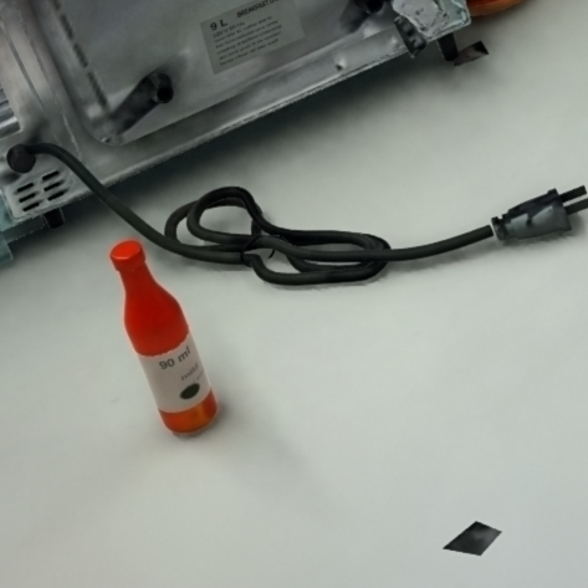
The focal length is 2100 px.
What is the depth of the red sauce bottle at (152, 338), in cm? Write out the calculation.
Actual size ~ 3.0 cm
Edge pixels: (133, 347), (188, 324)
Apparent size = sqrt((188 - 133)**2 + (347 - 324)**2) = 60 px
Distance from the camera = focal length * actual size / apparent size = 2100 * 3.0 / 60 = 105.0 cm
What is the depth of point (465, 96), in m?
1.323
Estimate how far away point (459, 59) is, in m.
1.361
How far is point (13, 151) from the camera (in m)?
1.250
